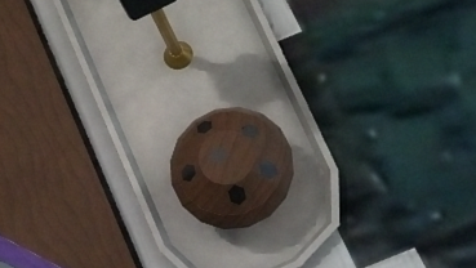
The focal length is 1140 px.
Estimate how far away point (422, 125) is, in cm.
46.4
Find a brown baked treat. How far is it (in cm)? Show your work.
Pixel: (244, 151)
Edge pixels: (170, 168), (294, 168)
Size in pixels = 294 - 170 = 124 px
True size ~ 4.8 cm
Distance = focal length * true size / size in pixels = 1140 * 4.8 / 124 = 44.1 cm
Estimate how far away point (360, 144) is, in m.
0.47
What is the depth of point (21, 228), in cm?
48.8
